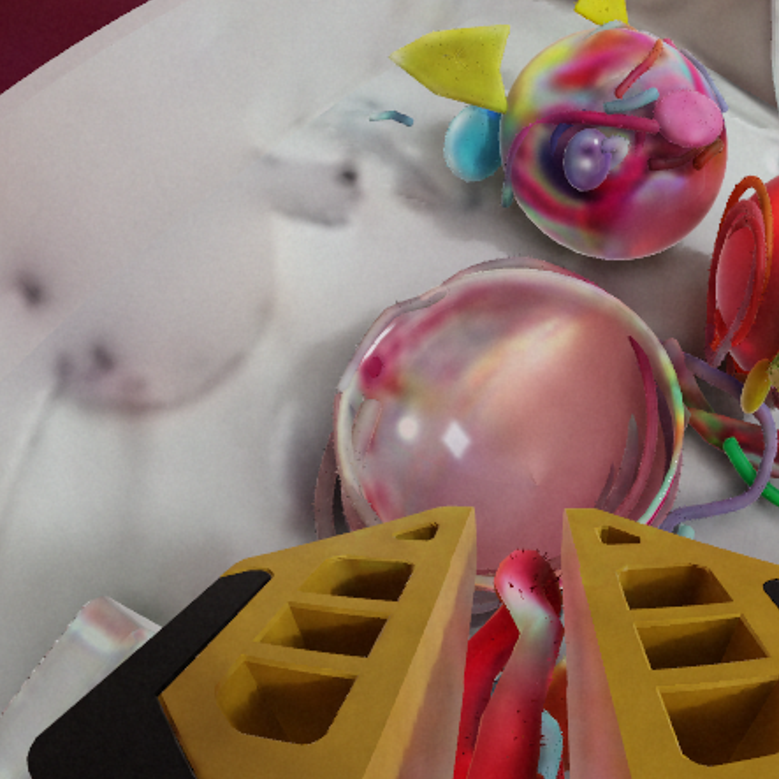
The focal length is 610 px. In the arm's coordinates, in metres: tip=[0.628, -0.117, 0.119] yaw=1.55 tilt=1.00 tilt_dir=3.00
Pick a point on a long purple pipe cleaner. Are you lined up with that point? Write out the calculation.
Long purple pipe cleaner: pixel (720, 505)
Going straight down, the gripper lands at: (470, 584)
Offset right in the picture ≈ 0.091 m
Offset up in the picture ≈ 0.031 m
Picture right, in the arm's axes = (cos(yaw), sin(yaw)) = (cos(1.55), sin(1.55)) = (0.021, 1.000)
Picture up, in the arm's axes = (-sin(yaw), cos(yaw)) = (-1.000, 0.021)
Move = offset right · picture right + offset up · picture up = 0.091 · (0.021, 1.000) + 0.031 · (-1.000, 0.021) = (-0.029, 0.092) m
Target = tip + move = (0.628, -0.117) + (-0.029, 0.092) = (0.599, -0.025) m
Distance to move = √((-0.029)² + 0.092²) = 0.096 m
Lined up (within 0.02 m)? 0.096 ≥ 0.02, so no
